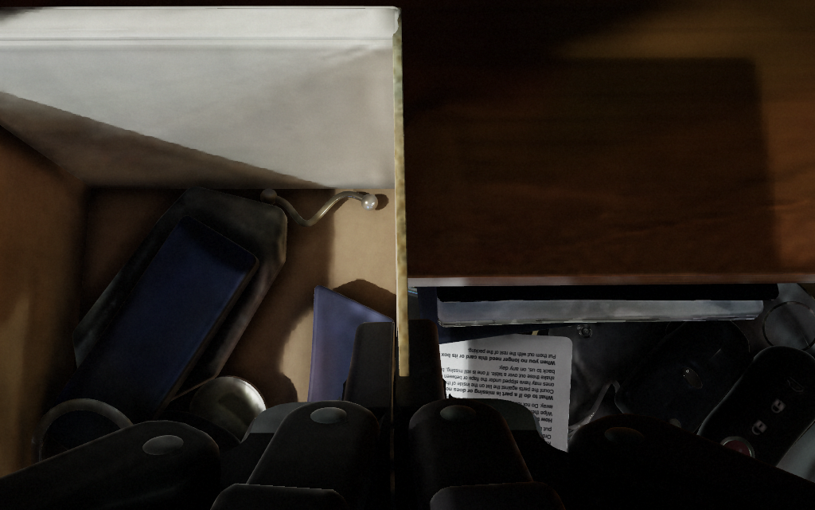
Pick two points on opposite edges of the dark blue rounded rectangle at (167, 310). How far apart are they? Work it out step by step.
Actual size ≈ 3.4 cm
Endpoints: (117, 272), (228, 357)
Apparent size = √((228 − 117)² + (357 − 272)²) = 140 px
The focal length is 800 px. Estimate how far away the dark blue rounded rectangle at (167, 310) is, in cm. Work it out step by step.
Distance = focal length × actual size / apparent size = 800 × 3.4 / 140 = 19.4 cm
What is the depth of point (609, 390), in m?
0.339
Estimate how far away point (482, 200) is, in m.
0.231
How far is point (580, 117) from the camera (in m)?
0.236
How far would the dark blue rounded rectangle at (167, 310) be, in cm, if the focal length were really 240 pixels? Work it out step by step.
Distance = focal length × actual size / apparent size = 240 × 3.4 / 140 = 5.8 cm
